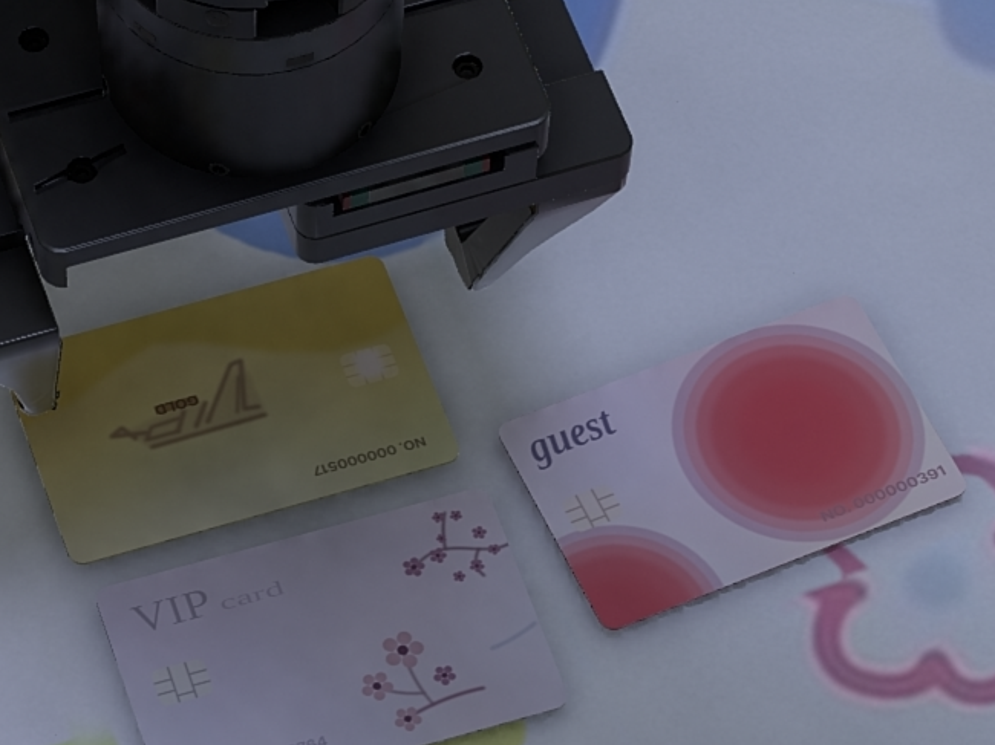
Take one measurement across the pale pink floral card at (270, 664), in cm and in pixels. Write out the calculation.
Actual size: about 8.6 cm
Edge pixels: (130, 704), (527, 593)
Apparent size = sqrt((527 - 130)^2 + (704 - 593)^2) = 412 px
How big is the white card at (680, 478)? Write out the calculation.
Actual size: about 8.6 cm
Edge pixels: (549, 530), (910, 390)
Apparent size = sqrt((910 - 549)^2 + (530 - 390)^2) = 387 px
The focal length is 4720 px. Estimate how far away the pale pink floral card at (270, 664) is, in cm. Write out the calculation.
Depth = focal length * actual size / apparent size = 4720 * 8.6 / 412 = 98.5 cm
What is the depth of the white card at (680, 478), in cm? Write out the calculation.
Depth = focal length * actual size / apparent size = 4720 * 8.6 / 387 = 104.9 cm
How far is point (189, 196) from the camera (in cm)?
87.5
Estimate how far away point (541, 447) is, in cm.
99.7
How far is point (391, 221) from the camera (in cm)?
89.6
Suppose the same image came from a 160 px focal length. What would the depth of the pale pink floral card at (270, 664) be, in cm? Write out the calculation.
Depth = focal length * actual size / apparent size = 160 * 8.6 / 412 = 3.3 cm
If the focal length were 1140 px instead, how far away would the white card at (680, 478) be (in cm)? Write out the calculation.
Depth = focal length * actual size / apparent size = 1140 * 8.6 / 387 = 25.3 cm
